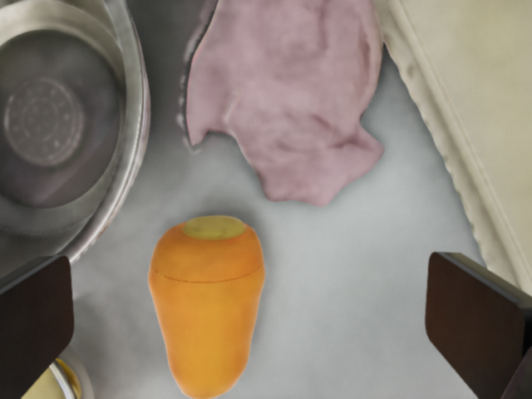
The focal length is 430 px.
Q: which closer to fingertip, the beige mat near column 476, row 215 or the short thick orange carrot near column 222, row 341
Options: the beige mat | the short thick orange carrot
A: the short thick orange carrot
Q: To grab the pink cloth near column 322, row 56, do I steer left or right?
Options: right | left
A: right
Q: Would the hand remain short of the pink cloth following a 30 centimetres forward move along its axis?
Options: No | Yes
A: No
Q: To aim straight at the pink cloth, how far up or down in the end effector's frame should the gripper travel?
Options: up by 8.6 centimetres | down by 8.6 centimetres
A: up by 8.6 centimetres
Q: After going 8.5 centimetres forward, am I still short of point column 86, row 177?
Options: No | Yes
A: Yes
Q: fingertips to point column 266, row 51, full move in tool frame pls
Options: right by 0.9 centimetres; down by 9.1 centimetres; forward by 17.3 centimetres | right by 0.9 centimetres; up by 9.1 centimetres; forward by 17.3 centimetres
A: right by 0.9 centimetres; up by 9.1 centimetres; forward by 17.3 centimetres
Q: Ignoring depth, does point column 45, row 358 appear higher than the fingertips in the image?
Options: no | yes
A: no
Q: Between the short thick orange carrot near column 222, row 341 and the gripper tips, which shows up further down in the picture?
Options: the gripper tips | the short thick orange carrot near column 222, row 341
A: the short thick orange carrot near column 222, row 341
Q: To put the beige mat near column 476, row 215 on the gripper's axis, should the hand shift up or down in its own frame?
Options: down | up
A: down
